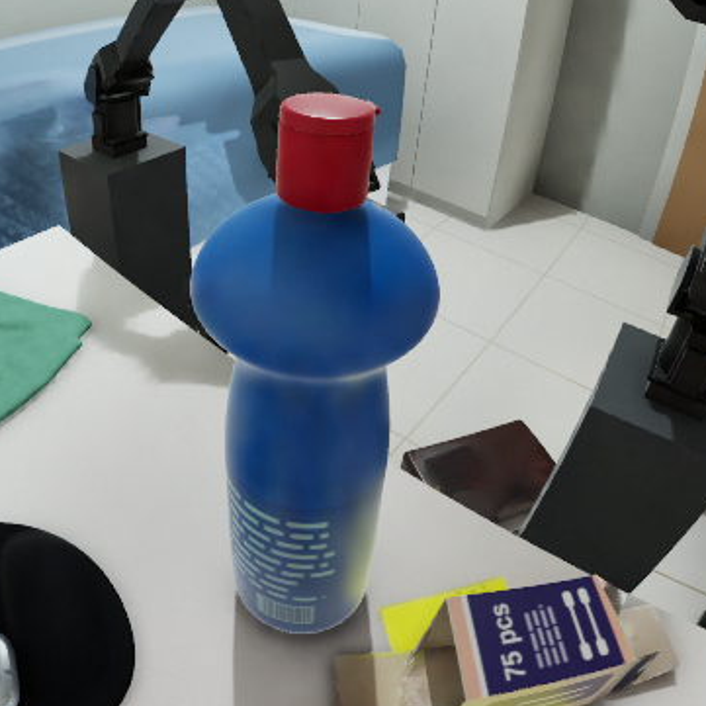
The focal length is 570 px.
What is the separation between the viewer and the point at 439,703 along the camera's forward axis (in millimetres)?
258

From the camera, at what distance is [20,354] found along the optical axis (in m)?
0.40

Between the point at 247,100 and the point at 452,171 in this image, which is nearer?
the point at 247,100

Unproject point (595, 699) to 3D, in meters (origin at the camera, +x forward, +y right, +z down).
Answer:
(0.253, 0.126, 0.193)

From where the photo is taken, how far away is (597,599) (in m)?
0.25

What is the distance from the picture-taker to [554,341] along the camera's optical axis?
1671 mm

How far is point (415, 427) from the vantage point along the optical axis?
4.585 ft

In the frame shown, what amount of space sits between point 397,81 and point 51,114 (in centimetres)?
121.4

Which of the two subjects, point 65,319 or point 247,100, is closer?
point 65,319

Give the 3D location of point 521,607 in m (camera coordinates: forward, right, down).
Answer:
(0.251, 0.079, 0.125)

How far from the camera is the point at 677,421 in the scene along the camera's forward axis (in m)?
0.43

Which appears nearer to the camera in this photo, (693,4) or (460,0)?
(693,4)

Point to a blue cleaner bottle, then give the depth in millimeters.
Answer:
(300, 353), 144 millimeters

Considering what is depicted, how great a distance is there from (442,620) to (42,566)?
0.21 metres

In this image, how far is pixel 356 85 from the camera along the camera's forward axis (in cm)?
161.4

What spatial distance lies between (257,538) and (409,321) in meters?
0.12

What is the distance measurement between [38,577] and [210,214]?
125.9 cm

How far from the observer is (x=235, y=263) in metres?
0.15
